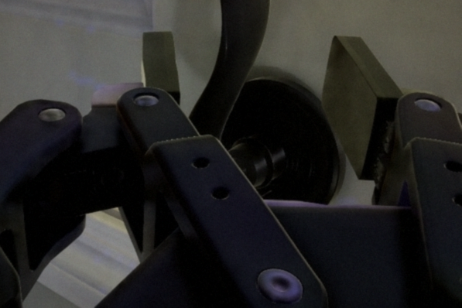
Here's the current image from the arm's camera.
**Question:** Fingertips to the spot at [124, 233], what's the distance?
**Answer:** Approx. 20.3 centimeters.

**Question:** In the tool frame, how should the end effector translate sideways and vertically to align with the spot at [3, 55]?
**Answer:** Left 11.9 centimeters, then down 9.0 centimeters.

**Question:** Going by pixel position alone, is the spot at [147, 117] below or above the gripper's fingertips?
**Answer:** Below.

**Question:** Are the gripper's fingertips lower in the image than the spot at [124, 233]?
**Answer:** No.

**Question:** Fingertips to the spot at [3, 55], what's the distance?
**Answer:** Approx. 26.5 centimeters.

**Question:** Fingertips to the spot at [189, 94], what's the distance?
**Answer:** Approx. 13.0 centimeters.

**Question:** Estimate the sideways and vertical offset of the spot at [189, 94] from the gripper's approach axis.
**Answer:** Left 0.7 centimeters, then down 6.6 centimeters.

